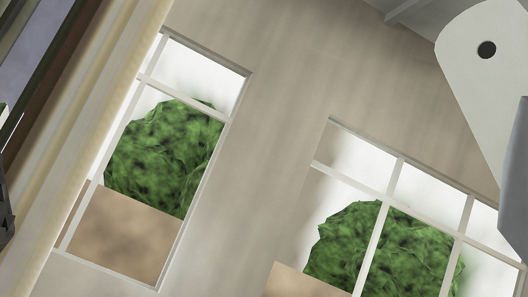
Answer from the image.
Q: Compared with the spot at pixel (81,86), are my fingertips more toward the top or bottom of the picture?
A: Bottom
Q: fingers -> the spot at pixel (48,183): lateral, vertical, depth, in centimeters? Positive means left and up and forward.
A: +5.6, -2.8, +5.1
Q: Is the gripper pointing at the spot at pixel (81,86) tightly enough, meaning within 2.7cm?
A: No
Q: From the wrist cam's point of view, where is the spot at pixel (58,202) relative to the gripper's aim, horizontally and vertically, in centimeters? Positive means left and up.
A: +5.3, -3.2
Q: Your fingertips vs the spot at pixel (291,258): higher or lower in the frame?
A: Higher
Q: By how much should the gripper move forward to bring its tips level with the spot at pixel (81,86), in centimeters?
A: 7.0
